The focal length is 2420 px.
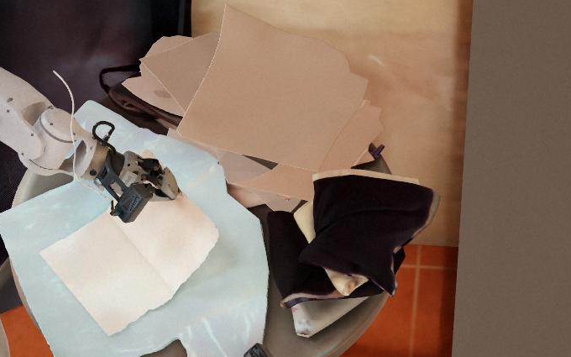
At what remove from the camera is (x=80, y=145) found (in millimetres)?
4209

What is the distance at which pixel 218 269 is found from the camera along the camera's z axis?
4.292m

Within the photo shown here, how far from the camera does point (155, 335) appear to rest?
13.811ft

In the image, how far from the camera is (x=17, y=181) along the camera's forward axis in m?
5.016

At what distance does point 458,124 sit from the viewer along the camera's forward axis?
4.830 metres

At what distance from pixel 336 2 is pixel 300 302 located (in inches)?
25.72

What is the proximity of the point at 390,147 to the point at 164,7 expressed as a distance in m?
0.625

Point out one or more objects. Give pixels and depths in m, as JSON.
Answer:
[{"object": "creased paper sheet", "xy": [124, 280], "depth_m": 4.277}, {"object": "large tan sheet", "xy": [264, 82], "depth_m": 4.518}, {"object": "folded garment", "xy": [318, 178], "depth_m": 4.254}, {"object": "dark bag", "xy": [123, 99], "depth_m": 4.501}, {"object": "black garment", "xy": [369, 240], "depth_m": 4.132}]

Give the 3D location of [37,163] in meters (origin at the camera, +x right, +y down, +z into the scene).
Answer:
(-0.425, -0.026, 4.149)

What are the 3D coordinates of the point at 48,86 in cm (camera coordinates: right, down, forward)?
(-46.3, -18.0, 472.0)

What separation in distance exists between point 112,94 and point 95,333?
525 mm

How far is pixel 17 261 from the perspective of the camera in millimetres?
4312

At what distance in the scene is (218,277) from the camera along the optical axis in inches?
168.53

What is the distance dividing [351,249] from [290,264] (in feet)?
0.430

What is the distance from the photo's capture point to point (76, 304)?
13.953ft
